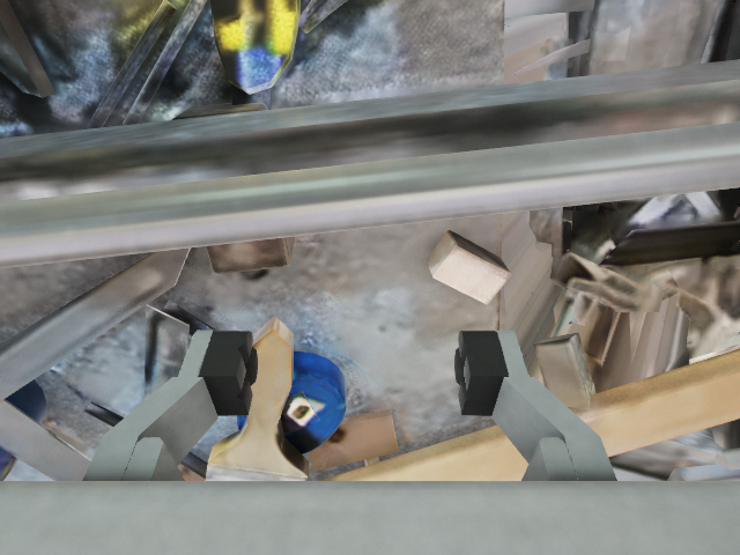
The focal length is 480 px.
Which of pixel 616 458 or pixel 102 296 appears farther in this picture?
pixel 616 458

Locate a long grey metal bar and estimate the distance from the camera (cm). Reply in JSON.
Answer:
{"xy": [544, 150], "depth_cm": 14.2}

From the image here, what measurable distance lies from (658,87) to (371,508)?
0.571 ft

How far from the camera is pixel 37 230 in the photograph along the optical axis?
0.459 ft

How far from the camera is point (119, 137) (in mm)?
182

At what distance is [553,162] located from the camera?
0.14 m

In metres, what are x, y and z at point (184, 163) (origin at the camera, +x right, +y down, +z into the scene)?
(-0.066, -0.041, 0.170)

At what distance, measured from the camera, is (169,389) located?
0.11 meters

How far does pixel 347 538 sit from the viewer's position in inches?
3.19

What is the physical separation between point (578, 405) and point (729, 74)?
22.7 centimetres

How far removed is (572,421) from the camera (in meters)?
0.11

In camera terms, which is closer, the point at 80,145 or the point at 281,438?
the point at 80,145

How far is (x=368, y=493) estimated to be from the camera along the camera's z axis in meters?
0.09

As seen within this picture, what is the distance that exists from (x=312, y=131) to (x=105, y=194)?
0.07 meters

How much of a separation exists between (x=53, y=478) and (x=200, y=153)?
268mm

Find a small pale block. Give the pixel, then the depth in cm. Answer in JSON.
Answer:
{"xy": [452, 268], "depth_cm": 26.9}

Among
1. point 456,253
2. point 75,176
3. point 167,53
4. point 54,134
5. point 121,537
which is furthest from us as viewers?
point 456,253

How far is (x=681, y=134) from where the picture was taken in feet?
0.47

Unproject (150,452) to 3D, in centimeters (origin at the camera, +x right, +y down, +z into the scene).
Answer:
(-4.6, 3.7, 10.1)
